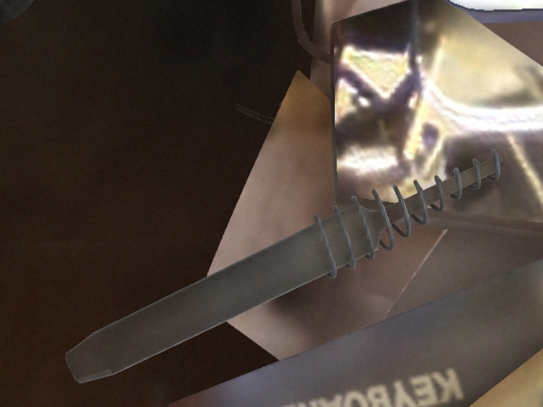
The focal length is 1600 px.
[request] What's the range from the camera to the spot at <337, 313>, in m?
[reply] Maybe 0.608m.
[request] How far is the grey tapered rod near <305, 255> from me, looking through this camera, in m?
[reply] 0.549m from the camera.
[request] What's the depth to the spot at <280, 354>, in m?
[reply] Roughly 0.608m from the viewpoint.
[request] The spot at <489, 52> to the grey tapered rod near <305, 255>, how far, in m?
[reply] Just about 0.102m.
